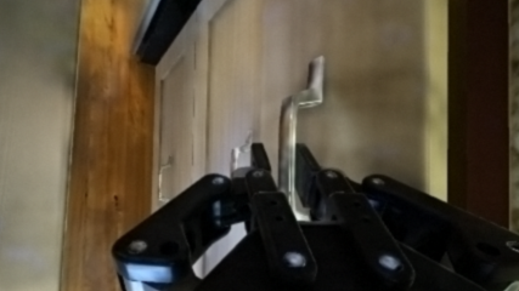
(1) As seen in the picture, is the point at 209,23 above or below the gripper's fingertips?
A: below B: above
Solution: B
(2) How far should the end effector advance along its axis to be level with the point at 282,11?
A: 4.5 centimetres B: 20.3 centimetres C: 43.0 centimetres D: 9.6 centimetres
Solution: D
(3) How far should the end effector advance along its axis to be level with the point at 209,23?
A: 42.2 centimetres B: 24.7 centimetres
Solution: A
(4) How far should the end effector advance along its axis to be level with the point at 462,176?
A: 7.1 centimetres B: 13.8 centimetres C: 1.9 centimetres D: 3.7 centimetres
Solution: B
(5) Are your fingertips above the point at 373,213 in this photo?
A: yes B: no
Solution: A
